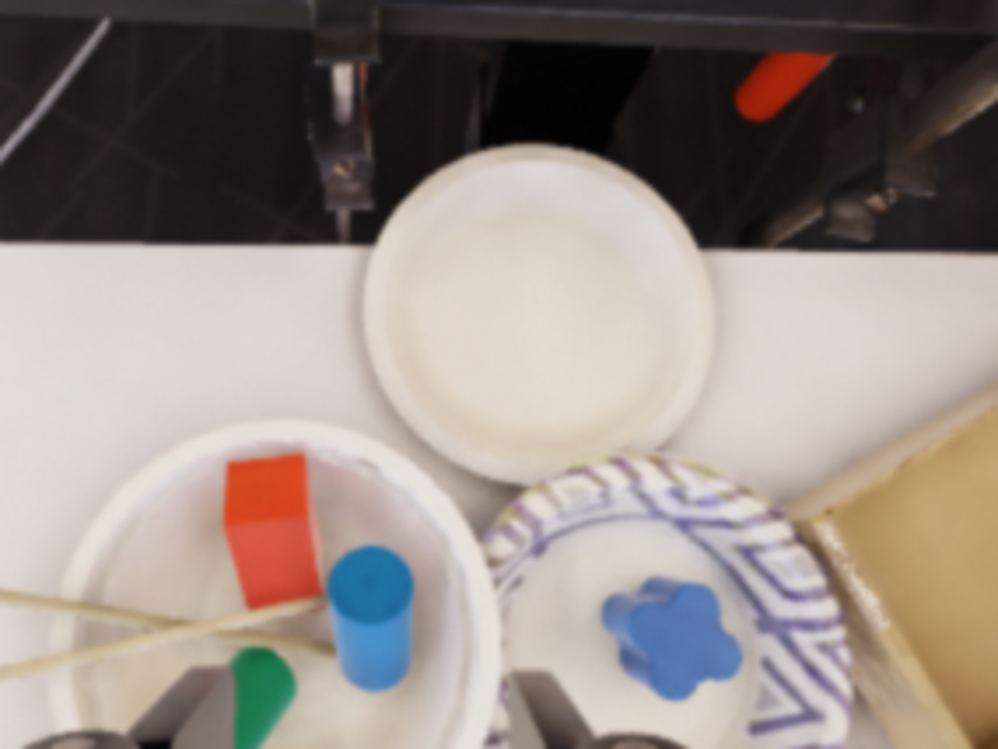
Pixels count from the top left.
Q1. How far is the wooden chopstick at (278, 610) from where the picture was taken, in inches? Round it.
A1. Depth: 12 inches.

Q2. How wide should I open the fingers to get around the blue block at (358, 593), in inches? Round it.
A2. Something like 1 inch.

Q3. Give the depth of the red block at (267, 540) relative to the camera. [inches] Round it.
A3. The red block at (267, 540) sits about 12 inches away.

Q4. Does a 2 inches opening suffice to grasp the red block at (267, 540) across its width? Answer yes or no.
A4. Yes

